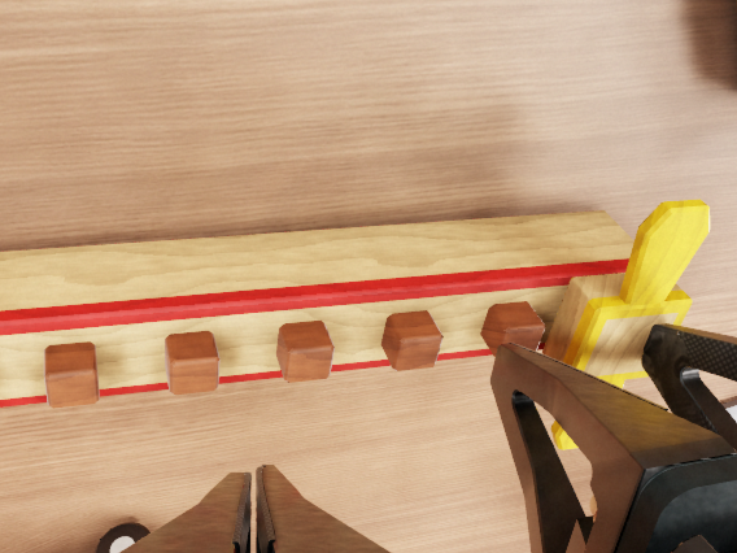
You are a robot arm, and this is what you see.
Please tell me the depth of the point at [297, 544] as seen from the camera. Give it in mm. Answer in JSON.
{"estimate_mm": 124}
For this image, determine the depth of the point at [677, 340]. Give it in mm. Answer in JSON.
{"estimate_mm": 237}
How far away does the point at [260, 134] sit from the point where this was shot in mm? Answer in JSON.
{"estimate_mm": 219}
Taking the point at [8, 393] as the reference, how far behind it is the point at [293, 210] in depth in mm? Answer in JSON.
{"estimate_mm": 33}
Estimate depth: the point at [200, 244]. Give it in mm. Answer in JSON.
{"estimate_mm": 230}
